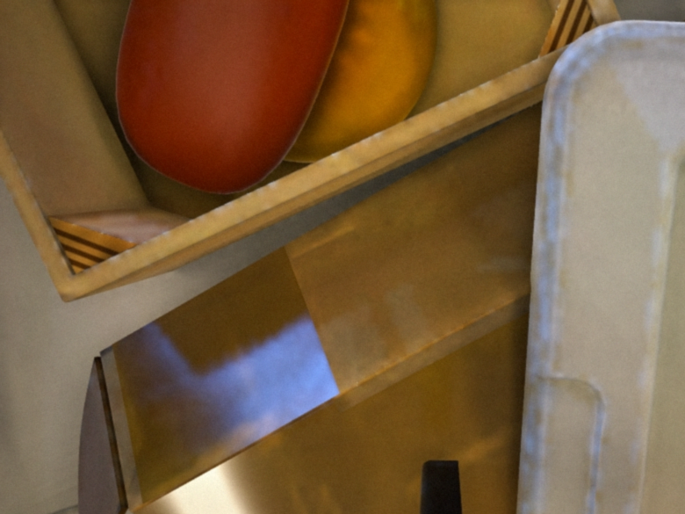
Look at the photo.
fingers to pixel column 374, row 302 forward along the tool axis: 3.5 centimetres.
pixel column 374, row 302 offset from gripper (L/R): 4.3 centimetres to the left.
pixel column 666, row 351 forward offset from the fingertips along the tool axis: 2.2 centimetres.
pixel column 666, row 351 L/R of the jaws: Right.
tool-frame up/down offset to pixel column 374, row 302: 3.0 centimetres up.
